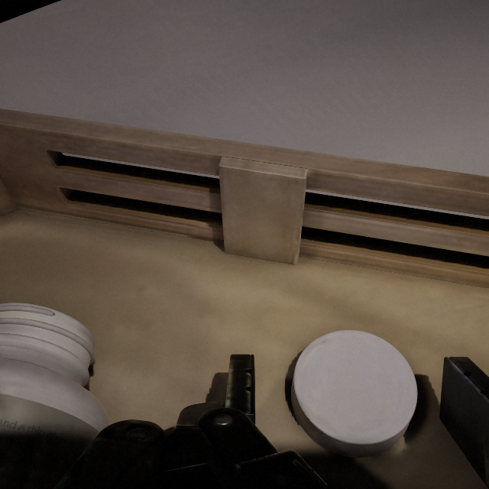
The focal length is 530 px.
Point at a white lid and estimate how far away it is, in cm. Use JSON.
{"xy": [361, 393], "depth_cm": 16.7}
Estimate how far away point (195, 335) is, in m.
0.193
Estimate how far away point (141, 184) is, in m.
0.203
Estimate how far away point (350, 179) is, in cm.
17.8
